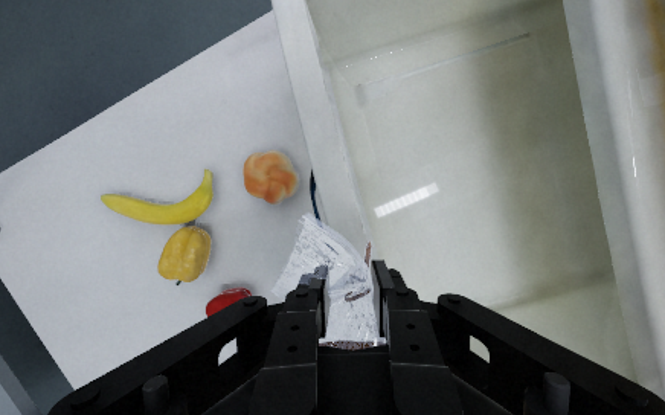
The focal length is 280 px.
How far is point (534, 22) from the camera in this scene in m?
0.302

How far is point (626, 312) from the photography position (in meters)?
0.197

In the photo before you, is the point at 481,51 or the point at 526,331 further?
the point at 481,51

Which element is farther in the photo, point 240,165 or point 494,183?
point 240,165

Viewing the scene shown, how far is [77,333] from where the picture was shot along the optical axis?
0.576 meters

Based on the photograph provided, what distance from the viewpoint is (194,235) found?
0.488 m

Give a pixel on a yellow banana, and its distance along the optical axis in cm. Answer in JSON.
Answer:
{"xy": [160, 211], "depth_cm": 49.5}

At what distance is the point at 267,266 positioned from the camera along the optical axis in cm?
53.7

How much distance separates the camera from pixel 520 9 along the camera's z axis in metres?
0.301

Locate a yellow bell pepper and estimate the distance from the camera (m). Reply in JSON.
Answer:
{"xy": [185, 261], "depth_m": 0.481}

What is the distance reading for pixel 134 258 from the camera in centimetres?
54.9

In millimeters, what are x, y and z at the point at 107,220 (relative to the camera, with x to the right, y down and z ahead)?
(-414, 22, 543)

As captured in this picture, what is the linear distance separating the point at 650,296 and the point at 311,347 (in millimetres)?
238

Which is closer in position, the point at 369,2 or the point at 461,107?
the point at 369,2

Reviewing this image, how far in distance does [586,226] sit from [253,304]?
403 mm

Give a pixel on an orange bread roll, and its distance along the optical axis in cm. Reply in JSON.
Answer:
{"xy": [269, 176], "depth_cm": 48.0}

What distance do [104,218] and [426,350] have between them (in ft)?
2.128

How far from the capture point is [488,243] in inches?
13.54

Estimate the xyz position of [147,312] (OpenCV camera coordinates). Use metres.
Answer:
(-0.351, 0.198, 0.562)

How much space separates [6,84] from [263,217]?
1598 millimetres
